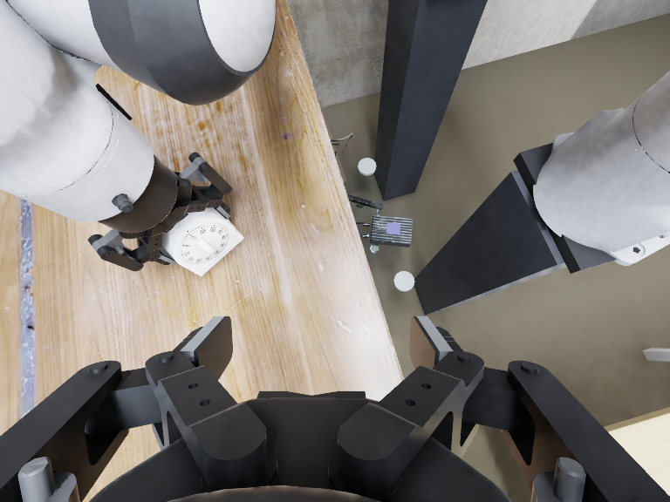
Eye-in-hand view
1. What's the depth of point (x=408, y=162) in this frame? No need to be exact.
About 1.12 m from the camera.
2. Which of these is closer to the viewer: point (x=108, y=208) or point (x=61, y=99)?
Point (x=61, y=99) sits closer.
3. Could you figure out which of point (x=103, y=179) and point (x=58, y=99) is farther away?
It's point (x=103, y=179).
